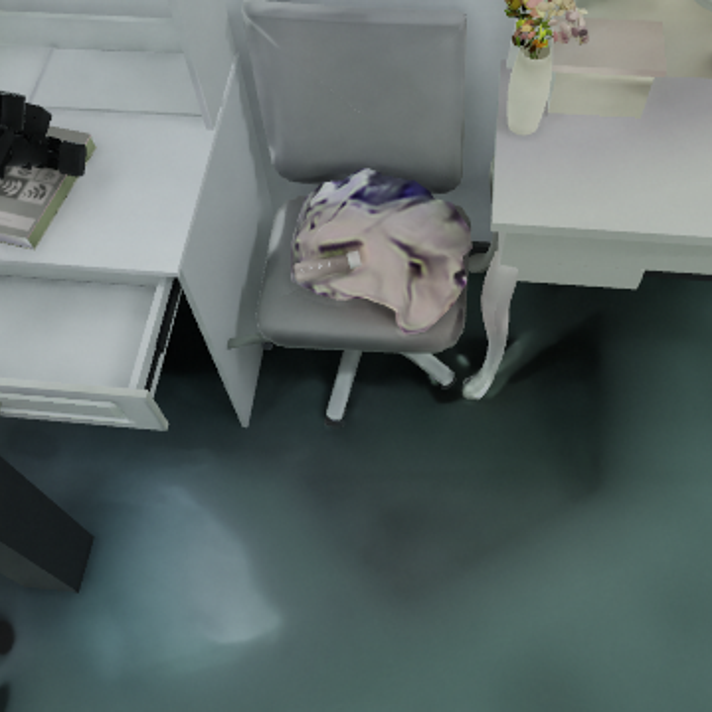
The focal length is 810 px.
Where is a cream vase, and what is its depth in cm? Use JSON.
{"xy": [527, 95], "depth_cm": 157.5}
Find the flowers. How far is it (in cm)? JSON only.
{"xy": [566, 30], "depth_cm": 141.7}
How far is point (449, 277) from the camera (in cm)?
184.8
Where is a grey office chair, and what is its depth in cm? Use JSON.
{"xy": [376, 84], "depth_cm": 177.1}
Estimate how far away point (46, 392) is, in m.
1.451
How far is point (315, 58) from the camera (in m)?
1.735
